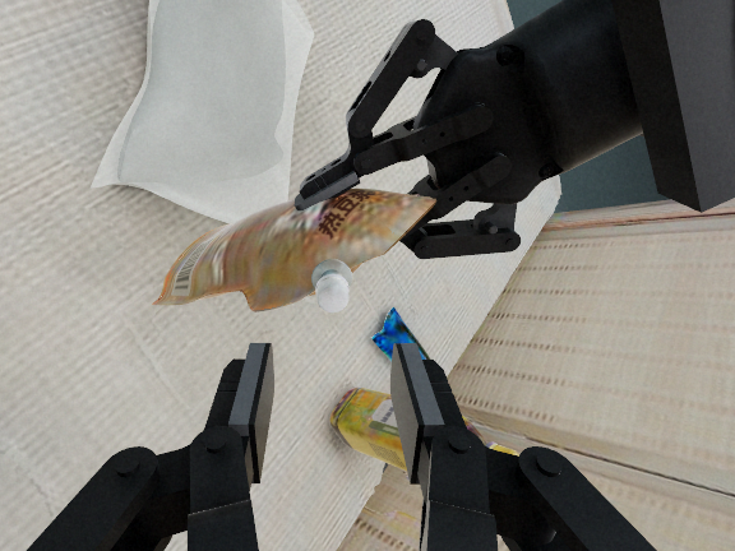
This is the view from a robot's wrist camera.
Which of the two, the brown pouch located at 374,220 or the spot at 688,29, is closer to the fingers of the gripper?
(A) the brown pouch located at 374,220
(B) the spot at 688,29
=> A
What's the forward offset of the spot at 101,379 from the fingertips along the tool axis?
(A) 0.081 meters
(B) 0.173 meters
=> B
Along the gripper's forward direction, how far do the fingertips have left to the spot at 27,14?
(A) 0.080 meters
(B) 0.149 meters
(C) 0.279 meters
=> C
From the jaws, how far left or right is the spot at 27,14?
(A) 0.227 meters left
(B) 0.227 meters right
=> A
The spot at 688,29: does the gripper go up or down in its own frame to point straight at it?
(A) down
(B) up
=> B
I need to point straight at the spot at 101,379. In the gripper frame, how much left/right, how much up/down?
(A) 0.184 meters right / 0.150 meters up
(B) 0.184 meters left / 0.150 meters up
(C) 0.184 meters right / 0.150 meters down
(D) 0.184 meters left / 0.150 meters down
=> D
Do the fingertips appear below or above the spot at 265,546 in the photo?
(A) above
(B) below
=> A
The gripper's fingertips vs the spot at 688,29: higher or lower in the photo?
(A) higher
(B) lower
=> B
